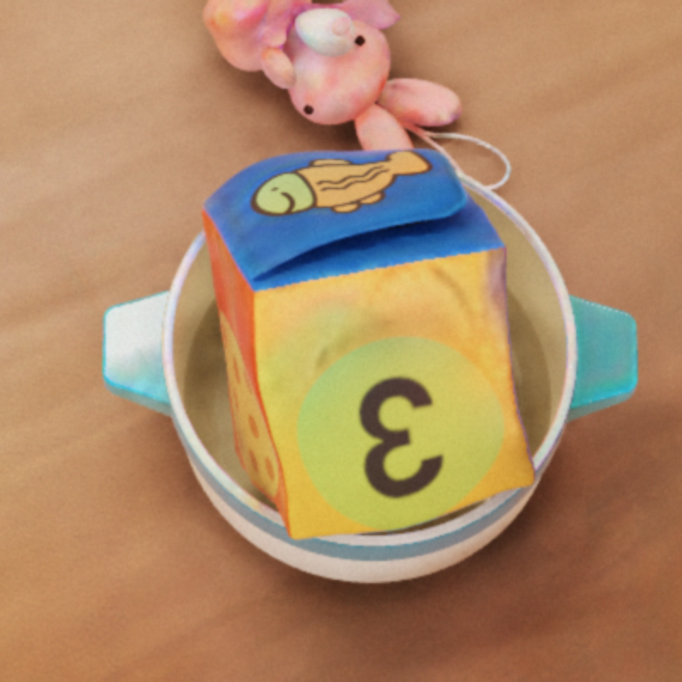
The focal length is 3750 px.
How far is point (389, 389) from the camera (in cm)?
106.9
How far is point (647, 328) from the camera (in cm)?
118.3
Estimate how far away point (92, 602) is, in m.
1.15
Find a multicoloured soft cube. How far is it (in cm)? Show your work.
Location: (427, 399)
Edge pixels: (342, 151), (396, 530)
Size in the image = √((396 − 342)² + (530 − 151)²) = 383 px
Real size ≈ 11.3 cm
Depth = focal length × real size / size in the image = 3750 × 11.3 / 383 = 110.6 cm
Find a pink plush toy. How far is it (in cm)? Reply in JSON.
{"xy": [335, 53], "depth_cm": 117.9}
